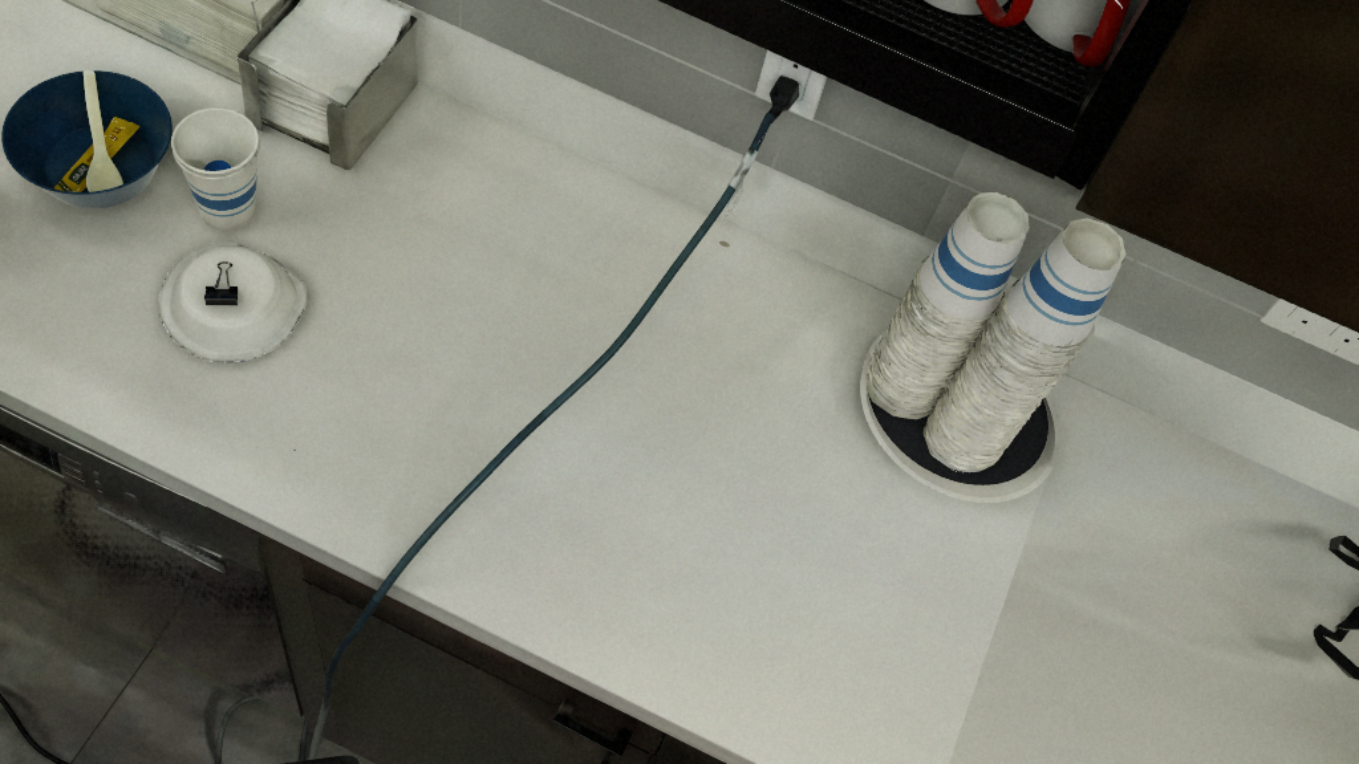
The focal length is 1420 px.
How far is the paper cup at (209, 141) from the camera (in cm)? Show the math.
Actual span ~ 8.8 cm
Edge pixels: (171, 141), (258, 141)
Span in pixels = 258 - 171 = 87 px
Distance from the camera = focal length * actual span / span in pixels = 1420 * 8.8 / 87 = 143.6 cm
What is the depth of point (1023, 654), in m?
1.476
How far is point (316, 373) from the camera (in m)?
1.518
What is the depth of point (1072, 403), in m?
1.648
